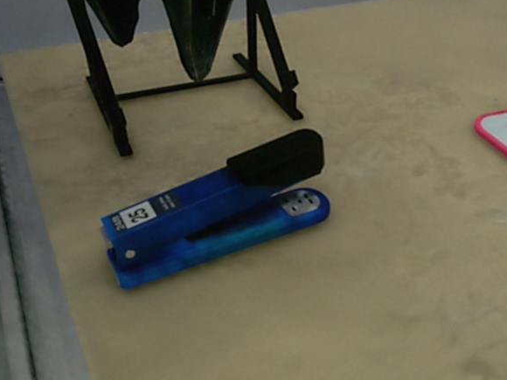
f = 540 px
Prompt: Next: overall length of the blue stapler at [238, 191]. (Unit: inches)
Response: 5.6

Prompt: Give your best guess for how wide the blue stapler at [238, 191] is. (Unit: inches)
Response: 2.1

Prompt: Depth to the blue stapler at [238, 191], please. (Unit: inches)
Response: 12.7

